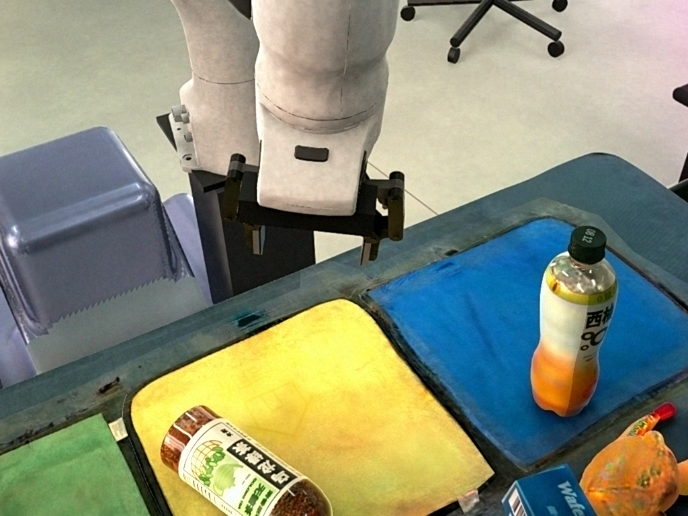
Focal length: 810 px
the orange drink bottle near (564, 377) z-depth = 76.4 cm
the brown bottle near (269, 481) ↔ the spot at pixel (643, 226) distance = 60.3 cm
further back: the brown bottle near (269, 481) or the spot at pixel (345, 216) = the brown bottle near (269, 481)
depth at the spot at pixel (510, 268) = 96.8 cm
the spot at pixel (602, 408) observed depth = 81.3 cm
